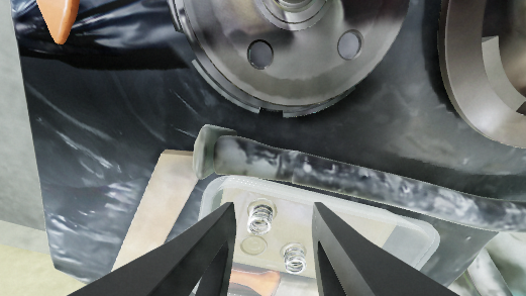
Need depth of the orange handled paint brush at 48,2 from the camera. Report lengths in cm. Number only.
12.0

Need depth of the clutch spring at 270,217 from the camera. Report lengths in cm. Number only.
17.4

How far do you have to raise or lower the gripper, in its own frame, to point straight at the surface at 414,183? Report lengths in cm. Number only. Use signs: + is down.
1.7

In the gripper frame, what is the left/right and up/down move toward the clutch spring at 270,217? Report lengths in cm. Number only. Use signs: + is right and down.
(-0.6, 5.8)

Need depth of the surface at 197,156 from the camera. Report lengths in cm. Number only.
12.0

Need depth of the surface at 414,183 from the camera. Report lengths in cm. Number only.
14.0

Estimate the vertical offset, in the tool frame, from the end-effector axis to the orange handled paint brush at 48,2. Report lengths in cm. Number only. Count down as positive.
-7.9

